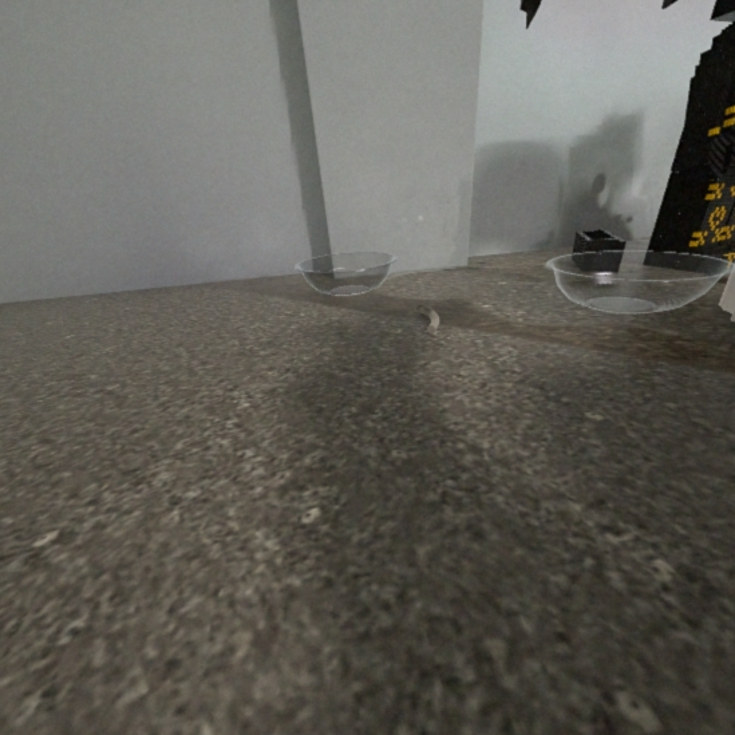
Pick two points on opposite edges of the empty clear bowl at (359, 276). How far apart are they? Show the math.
True size ≈ 14.0 cm
Opposite edges: (302, 273), (389, 273)
Size in the image = 389 - 302 = 87 px
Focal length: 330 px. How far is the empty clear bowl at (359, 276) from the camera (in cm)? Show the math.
Depth = focal length × true size / size in the image = 330 × 14.0 / 87 = 53.1 cm
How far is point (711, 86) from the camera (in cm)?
40.1
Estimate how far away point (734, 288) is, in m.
0.36
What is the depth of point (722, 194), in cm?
47.6
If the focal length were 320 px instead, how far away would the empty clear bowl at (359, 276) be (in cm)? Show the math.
Depth = focal length × true size / size in the image = 320 × 14.0 / 87 = 51.5 cm
